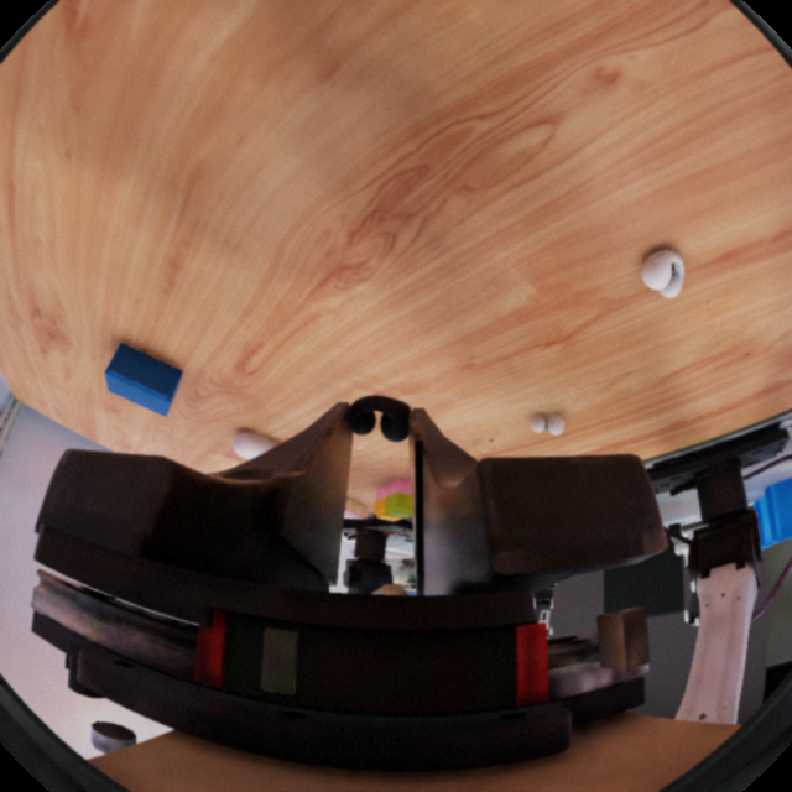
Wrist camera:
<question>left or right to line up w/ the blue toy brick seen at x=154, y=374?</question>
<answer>left</answer>
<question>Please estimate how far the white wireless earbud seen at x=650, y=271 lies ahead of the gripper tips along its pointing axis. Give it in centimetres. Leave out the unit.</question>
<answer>4.5</answer>
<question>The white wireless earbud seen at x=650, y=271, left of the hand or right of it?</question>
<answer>right</answer>
